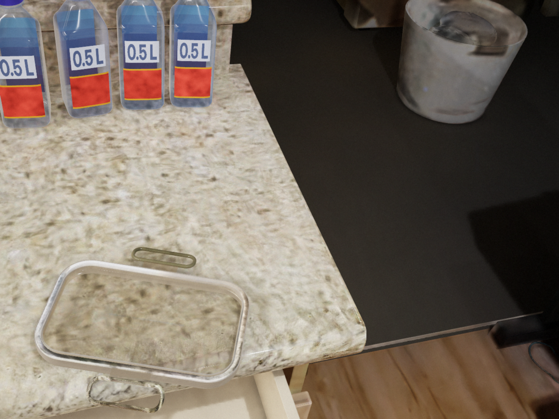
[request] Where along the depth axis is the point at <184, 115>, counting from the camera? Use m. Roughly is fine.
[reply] Around 0.9 m.
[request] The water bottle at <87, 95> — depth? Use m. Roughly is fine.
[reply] Estimated at 0.8 m.
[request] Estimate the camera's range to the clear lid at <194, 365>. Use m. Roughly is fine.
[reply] 0.6 m from the camera.
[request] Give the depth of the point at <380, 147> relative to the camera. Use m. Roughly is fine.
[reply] It's about 2.3 m away.
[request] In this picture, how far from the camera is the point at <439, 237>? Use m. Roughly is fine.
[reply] About 2.0 m.
